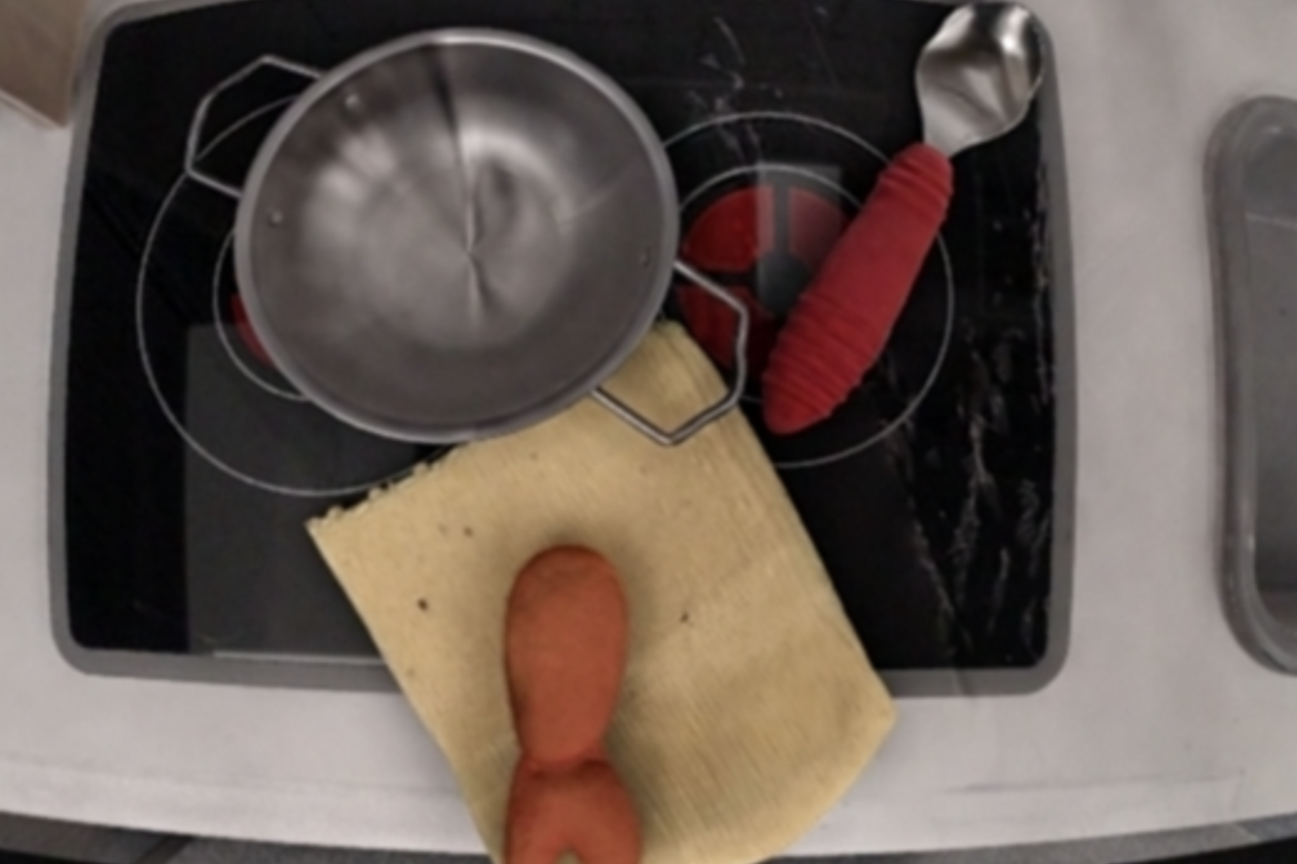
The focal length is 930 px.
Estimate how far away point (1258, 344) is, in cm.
28.7
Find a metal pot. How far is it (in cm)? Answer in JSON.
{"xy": [531, 227], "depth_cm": 21.6}
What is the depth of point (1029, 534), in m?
0.224
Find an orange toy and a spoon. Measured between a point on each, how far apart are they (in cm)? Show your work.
Orange toy: at (561, 710), depth ≈ 19.4 cm
Spoon: at (842, 334), depth ≈ 20.4 cm
Gap in the image plane ≈ 10.5 cm
Depth gap = 20.4 - 19.4 = 1.0 cm
Straight-line distance = sqrt(gap in the image plane^2 + depth gap^2) = sqrt(10.5^2 + 1.0^2) = 10.5 cm
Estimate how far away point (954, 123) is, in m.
0.212
